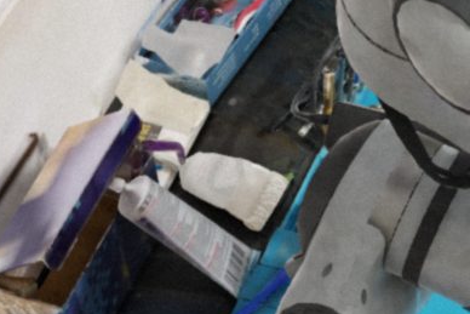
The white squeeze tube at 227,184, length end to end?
Taking its longest dimension, the white squeeze tube at 227,184 measures about 0.09 m.
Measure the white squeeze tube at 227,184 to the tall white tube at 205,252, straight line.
The distance from the white squeeze tube at 227,184 to the tall white tube at 205,252 is 0.10 m.
